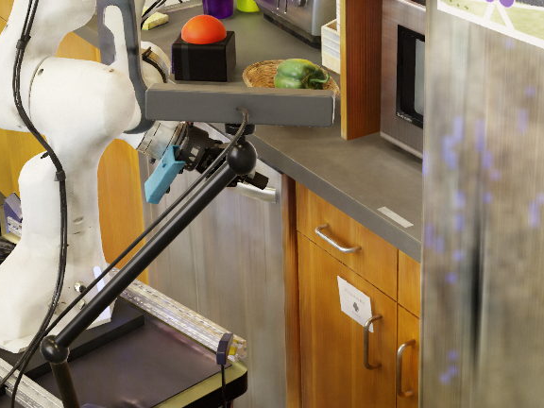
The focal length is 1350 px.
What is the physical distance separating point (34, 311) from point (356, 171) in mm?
618

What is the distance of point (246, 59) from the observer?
8.980 feet

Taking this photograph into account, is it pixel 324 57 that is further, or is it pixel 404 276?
pixel 324 57

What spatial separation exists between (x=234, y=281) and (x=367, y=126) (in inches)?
17.85

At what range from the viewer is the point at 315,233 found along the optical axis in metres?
2.34

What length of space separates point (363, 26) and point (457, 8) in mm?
819

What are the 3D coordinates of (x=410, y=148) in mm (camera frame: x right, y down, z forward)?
(232, -93, 2263)

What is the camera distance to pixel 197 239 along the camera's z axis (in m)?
2.72

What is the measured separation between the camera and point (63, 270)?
6.097 ft

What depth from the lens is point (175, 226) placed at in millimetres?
1308

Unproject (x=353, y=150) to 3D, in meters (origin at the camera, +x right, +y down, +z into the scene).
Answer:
(0.141, -0.092, 2.321)

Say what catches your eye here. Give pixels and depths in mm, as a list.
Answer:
- orange-topped black box [196,43]: 2602 mm

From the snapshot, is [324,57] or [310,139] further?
[324,57]

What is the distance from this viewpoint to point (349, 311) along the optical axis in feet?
7.57

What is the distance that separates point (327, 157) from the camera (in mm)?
2300

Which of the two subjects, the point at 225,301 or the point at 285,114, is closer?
the point at 285,114

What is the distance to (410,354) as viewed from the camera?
217.7cm

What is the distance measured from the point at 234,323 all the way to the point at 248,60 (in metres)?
0.53
